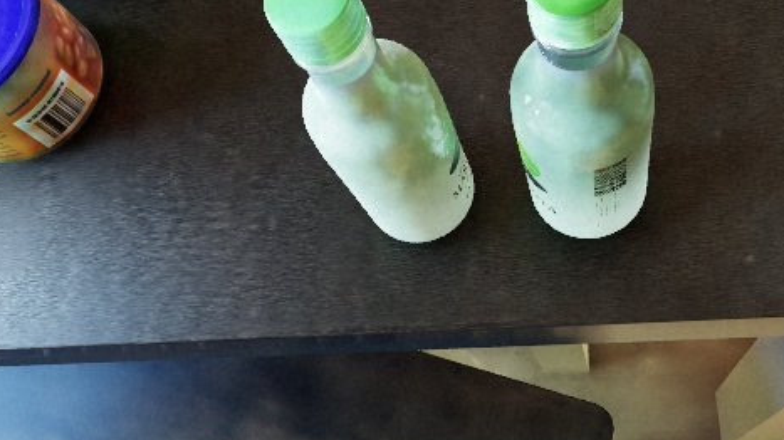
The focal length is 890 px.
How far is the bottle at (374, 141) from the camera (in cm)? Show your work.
Actual span ≈ 4.5 cm
Edges: (332, 167), (442, 102)
Span in pixels = √((442 − 332)² + (167 − 102)²) = 128 px
Depth = focal length × actual span / span in pixels = 890 × 4.5 / 128 = 31.3 cm
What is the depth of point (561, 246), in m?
0.38
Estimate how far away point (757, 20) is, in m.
0.39
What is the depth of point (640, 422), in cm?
104.3
